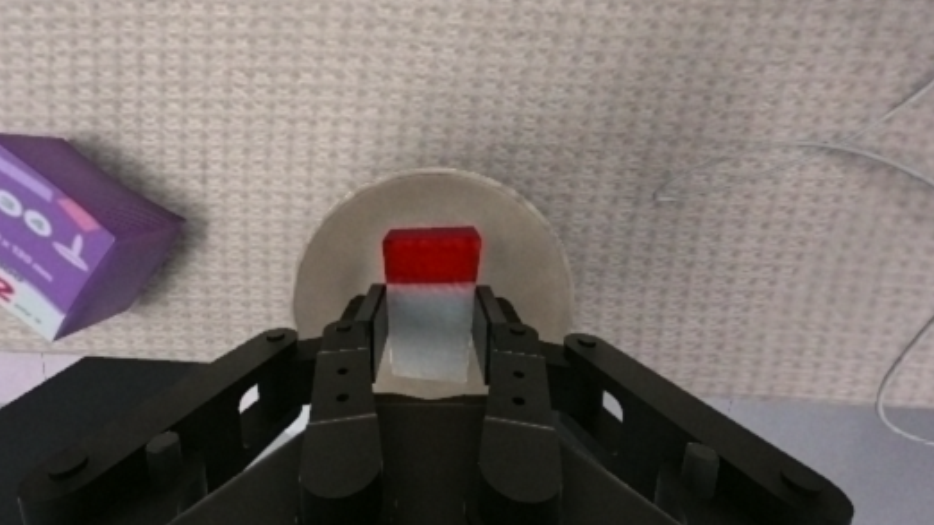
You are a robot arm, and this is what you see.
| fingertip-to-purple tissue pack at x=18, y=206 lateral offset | left: 17.4 centimetres |
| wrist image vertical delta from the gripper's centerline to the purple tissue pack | up: 4.1 centimetres |
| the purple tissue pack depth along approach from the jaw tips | 1.2 centimetres |
